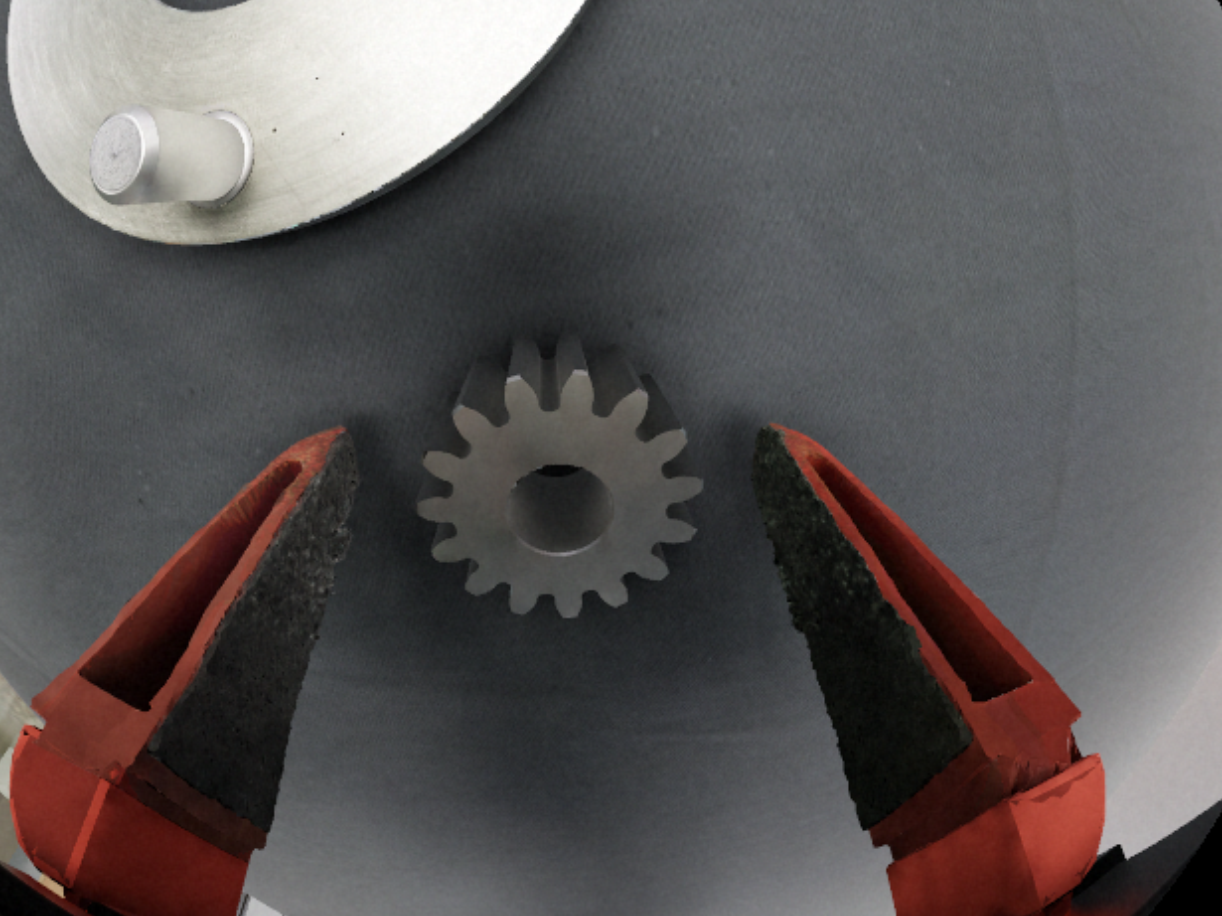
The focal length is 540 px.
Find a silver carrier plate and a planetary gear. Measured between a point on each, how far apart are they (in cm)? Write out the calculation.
Silver carrier plate: pixel (398, 36), depth ≈ 6.9 cm
Planetary gear: pixel (519, 404), depth ≈ 7.2 cm
Difference in the image plane ≈ 6.0 cm
Depth difference = 7.2 − 6.9 = 0.3 cm
Straight-line distance = √(difference in the image plane² + depth difference²) = √(6.0² + 0.3²) = 6.0 cm
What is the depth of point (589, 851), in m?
0.167
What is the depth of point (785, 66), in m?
0.076
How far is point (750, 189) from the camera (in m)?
0.085
